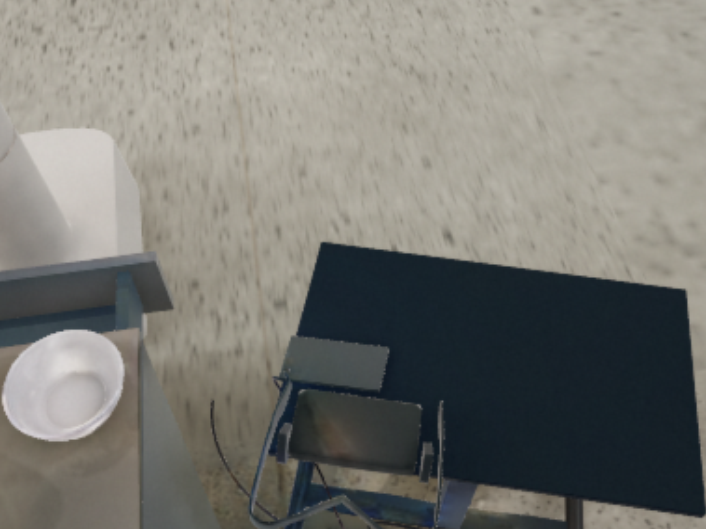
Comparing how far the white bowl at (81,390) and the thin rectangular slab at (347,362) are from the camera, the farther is the thin rectangular slab.
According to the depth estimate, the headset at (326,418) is 41.9 in from the camera.
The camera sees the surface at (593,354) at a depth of 46.5 in.
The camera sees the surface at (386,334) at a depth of 47.1 in.
